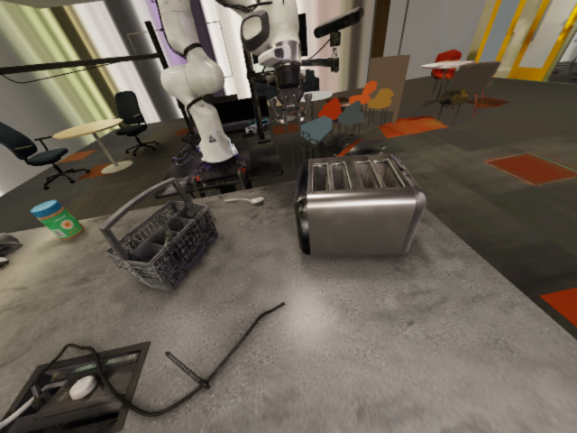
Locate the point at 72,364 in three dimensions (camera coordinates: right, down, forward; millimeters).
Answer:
(-440, 302, 421)

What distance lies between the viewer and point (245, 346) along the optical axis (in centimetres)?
41.2

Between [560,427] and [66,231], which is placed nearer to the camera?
[560,427]

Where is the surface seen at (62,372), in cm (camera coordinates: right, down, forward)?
(-46.0, 31.7, 42.2)

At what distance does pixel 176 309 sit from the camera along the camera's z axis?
1.611 feet

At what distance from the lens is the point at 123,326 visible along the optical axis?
0.47 meters

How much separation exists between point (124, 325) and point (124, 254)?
0.16m

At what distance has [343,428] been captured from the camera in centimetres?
31.1

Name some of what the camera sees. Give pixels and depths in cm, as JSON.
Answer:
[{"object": "peanut butter jar", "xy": [67, 228], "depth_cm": 73.2}, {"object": "dark gray basket", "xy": [146, 267], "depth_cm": 47.2}]

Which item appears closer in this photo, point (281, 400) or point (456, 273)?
point (281, 400)

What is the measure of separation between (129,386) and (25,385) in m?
0.22

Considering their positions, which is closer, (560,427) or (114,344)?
(560,427)

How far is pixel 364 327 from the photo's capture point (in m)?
0.41

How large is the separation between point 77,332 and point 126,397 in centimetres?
23.0

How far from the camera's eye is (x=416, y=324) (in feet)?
1.34

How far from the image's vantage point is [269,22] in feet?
1.86

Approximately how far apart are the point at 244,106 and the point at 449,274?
1.44 m

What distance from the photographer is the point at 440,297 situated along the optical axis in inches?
17.42
